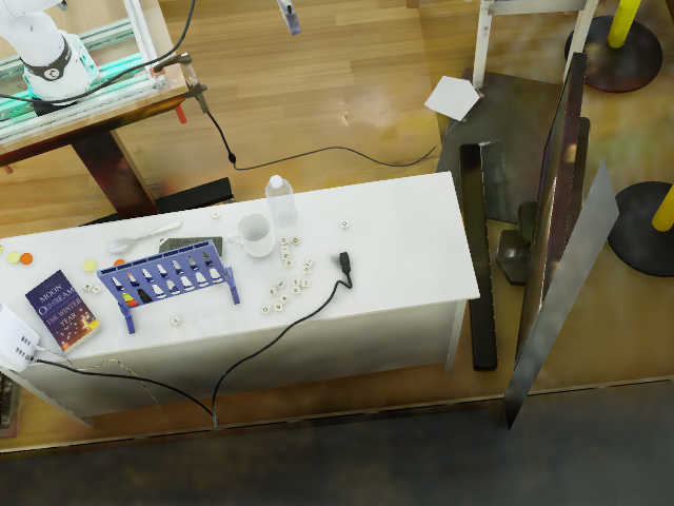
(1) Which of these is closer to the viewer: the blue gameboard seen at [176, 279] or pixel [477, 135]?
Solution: the blue gameboard seen at [176, 279]
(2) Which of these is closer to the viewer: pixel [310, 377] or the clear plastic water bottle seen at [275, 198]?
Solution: the clear plastic water bottle seen at [275, 198]
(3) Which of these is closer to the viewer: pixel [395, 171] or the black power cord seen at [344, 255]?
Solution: the black power cord seen at [344, 255]
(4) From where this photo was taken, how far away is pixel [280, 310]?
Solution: 1.94 m
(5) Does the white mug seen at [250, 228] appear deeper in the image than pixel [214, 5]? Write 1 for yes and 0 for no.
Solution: 0
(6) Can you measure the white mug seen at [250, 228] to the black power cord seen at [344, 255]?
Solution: 0.25 m
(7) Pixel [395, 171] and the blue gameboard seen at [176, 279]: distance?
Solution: 1.16 m
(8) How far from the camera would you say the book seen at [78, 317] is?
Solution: 1.95 m
